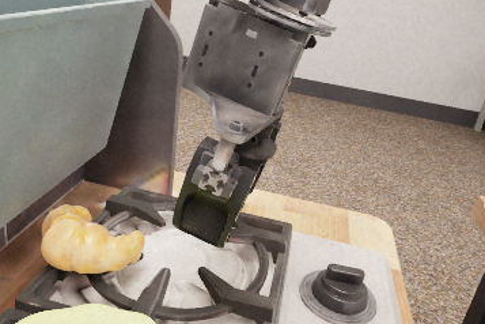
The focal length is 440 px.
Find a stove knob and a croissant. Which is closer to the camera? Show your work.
Stove knob: at (347, 294), depth ≈ 26.8 cm
Croissant: at (97, 245), depth ≈ 24.0 cm
Depths: 24.0 < 26.8
Answer: croissant
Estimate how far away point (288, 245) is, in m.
0.31
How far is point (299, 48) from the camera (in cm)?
18.5
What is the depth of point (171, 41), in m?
0.34
